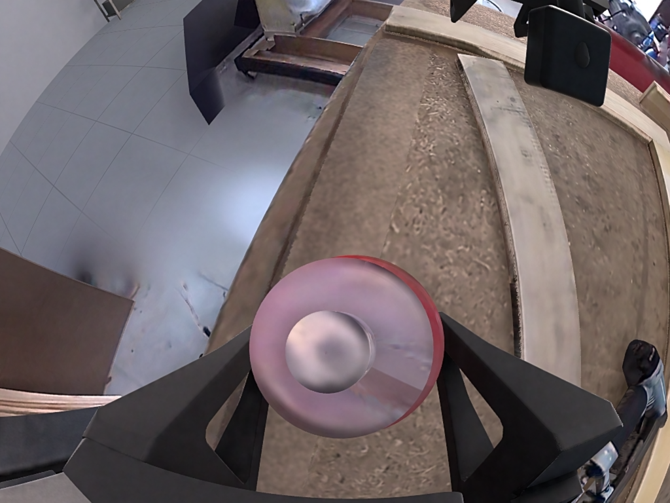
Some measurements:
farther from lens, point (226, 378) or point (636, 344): point (636, 344)
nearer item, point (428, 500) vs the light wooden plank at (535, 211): point (428, 500)
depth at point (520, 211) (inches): 10.8
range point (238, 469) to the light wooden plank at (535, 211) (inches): 13.4
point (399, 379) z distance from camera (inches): 2.3
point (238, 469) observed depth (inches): 3.0
